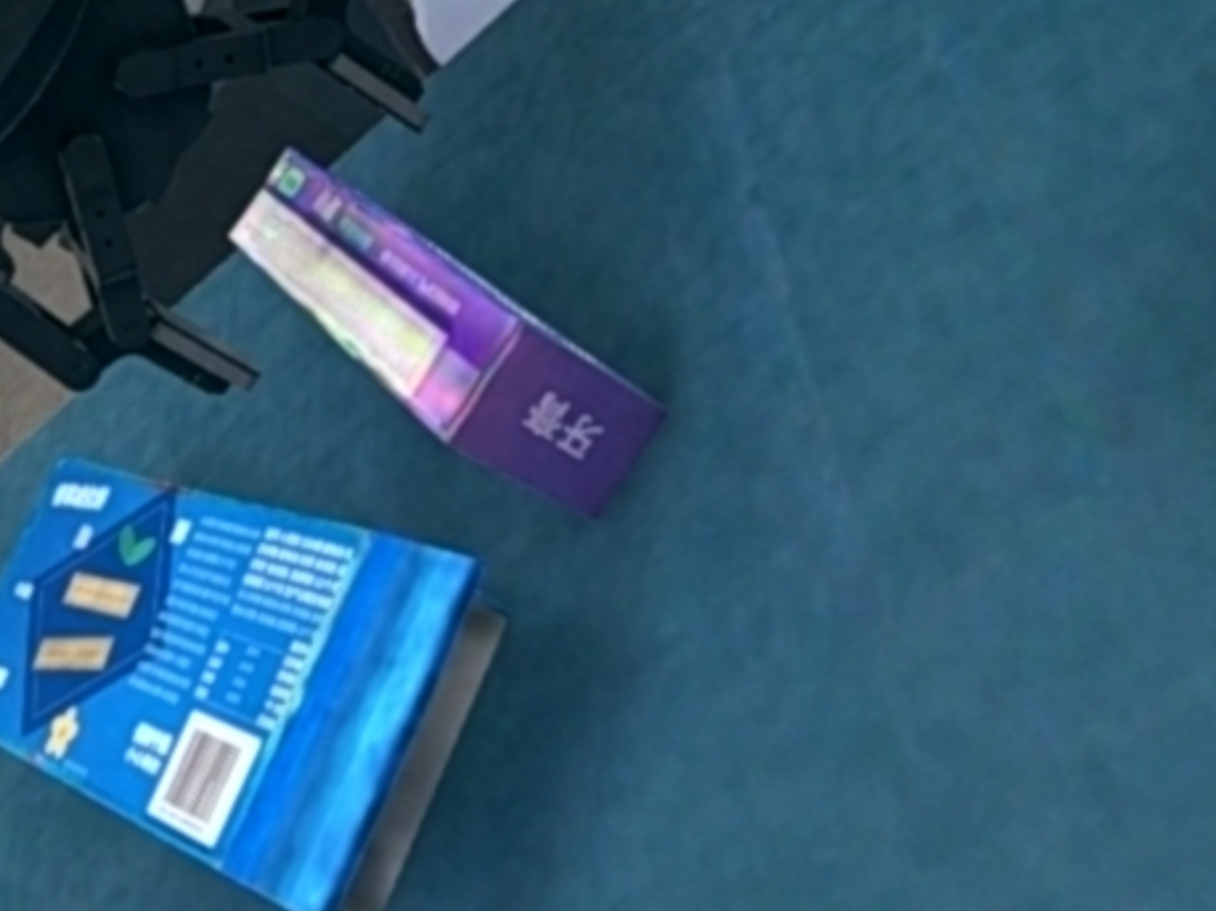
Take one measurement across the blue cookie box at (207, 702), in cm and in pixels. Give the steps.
True size ≈ 9.7 cm
Opposite edges: (151, 831), (291, 511)
Size in pixels = √((291 − 151)² + (831 − 511)²) = 349 px
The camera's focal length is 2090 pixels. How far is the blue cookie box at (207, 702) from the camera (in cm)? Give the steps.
Depth = focal length × true size / size in pixels = 2090 × 9.7 / 349 = 58.1 cm
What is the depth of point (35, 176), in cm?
57.9
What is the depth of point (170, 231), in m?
1.000
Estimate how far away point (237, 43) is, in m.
0.581
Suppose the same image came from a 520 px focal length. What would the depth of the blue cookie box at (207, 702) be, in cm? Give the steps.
Depth = focal length × true size / size in pixels = 520 × 9.7 / 349 = 14.5 cm
